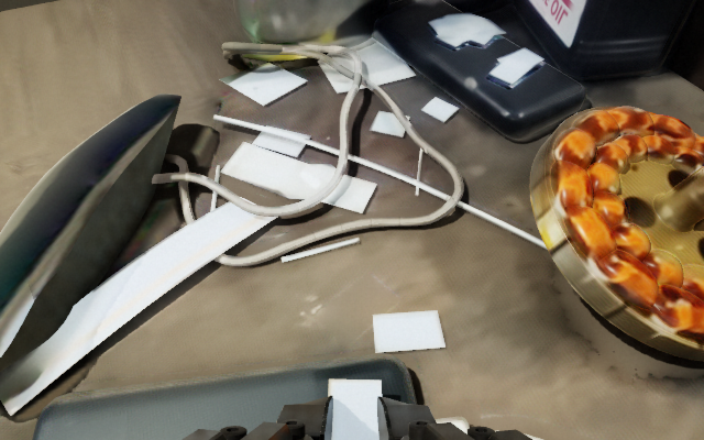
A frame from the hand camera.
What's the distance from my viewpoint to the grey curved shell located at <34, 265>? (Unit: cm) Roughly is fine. 20 cm
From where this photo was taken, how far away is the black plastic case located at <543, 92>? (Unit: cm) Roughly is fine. 32 cm
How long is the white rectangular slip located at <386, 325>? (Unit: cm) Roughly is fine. 3 cm
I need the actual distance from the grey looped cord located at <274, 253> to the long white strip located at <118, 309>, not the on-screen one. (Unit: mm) 73 mm
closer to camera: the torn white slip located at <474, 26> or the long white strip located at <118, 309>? the long white strip
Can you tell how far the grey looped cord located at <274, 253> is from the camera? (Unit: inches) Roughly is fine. 10 in
